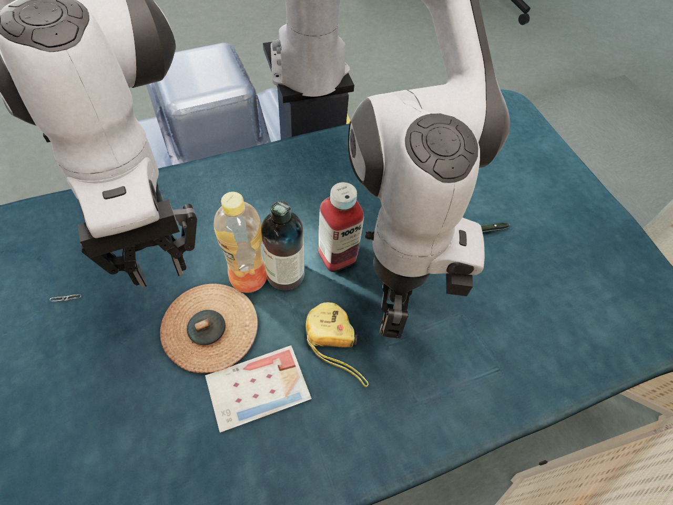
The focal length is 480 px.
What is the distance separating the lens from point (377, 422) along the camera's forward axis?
720mm

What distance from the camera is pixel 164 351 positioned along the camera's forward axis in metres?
0.762

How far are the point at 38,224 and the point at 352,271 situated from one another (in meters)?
0.582

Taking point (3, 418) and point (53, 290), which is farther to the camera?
point (53, 290)

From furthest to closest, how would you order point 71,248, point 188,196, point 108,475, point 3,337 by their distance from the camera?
point 188,196
point 71,248
point 3,337
point 108,475

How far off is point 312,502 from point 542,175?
773mm

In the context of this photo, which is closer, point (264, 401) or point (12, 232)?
point (264, 401)

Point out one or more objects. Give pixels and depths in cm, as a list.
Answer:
- round dark grey lid [205,321]: 75.6 cm
- dark brown bottle [279,255]: 73.3 cm
- red juice bottle [346,222]: 73.7 cm
- fruit drink bottle [235,234]: 67.7 cm
- yellow tape measure [324,330]: 75.7 cm

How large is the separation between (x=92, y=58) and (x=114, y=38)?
0.317 feet

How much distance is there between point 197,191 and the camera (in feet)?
3.079

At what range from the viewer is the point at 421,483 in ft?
2.242

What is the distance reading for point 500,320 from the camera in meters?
0.823

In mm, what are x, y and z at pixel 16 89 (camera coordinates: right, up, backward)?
(-286, 145, -427)

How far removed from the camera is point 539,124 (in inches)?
43.06

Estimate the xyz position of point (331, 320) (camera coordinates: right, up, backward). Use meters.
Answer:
(-0.008, -0.109, -0.767)

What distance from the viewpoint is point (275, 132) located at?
60.26 inches

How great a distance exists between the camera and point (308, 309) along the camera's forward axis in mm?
815

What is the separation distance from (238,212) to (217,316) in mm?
207
